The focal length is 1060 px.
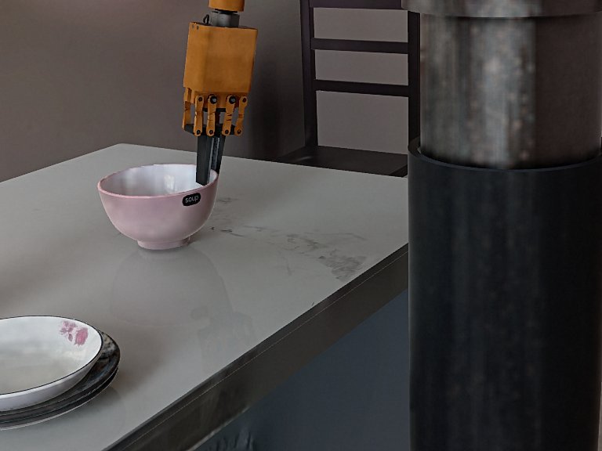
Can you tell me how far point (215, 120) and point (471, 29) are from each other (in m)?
0.675

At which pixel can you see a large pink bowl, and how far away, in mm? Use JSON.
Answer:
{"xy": [141, 214], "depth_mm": 1275}

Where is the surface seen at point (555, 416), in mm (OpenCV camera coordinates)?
(195, 147, 812)

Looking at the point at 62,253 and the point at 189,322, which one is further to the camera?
the point at 62,253

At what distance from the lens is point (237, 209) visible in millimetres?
1493

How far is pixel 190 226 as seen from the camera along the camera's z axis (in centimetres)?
130.4

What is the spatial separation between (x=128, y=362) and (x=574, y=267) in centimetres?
45.2

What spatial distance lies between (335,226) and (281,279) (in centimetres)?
20.2

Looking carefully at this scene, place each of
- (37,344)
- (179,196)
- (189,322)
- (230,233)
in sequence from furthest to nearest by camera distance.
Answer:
1. (230,233)
2. (179,196)
3. (189,322)
4. (37,344)

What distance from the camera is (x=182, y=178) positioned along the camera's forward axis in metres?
1.402

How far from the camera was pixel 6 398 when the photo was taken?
2.849ft

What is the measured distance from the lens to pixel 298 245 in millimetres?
1336

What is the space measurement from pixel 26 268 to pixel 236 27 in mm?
392

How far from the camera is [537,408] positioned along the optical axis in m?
0.805

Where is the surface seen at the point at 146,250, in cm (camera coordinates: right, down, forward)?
(-19.5, 3.2, 133.4)

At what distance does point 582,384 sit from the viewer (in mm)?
817

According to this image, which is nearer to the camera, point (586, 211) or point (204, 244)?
point (586, 211)

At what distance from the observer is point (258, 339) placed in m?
1.063
